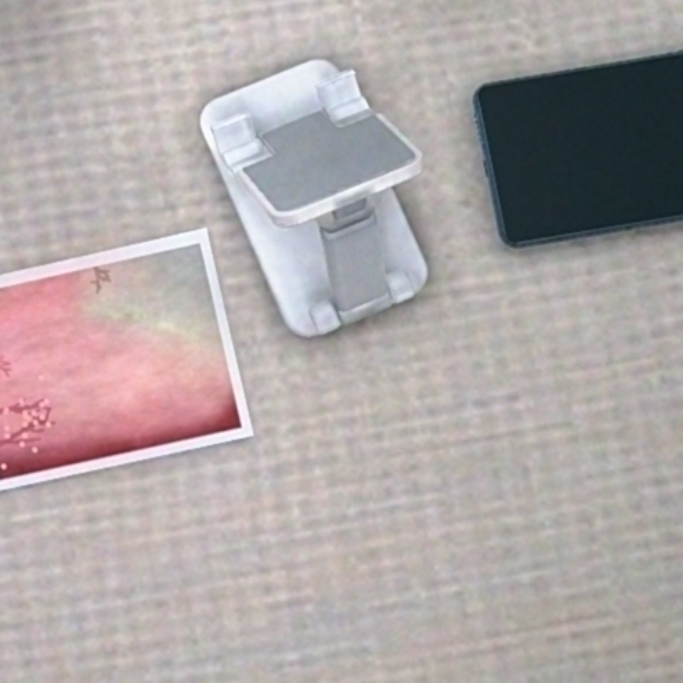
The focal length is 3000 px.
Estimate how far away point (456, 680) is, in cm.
125.5
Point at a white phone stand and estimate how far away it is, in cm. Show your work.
Pixel: (351, 264)
Endpoints: (281, 71), (384, 309)
Size in the image = √((384 - 281)² + (309 - 71)²) = 259 px
Physical size ≈ 11.3 cm
Depth = focal length · physical size / size in the image = 3000 · 11.3 / 259 = 130.9 cm
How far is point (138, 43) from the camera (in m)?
1.310
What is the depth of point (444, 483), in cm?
127.3
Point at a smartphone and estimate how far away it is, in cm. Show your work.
Pixel: (544, 147)
Endpoints: (654, 55), (682, 222)
Size in the image = √((682 - 654)² + (222 - 55)²) = 169 px
Physical size ≈ 7.4 cm
Depth = focal length · physical size / size in the image = 3000 · 7.4 / 169 = 131.4 cm
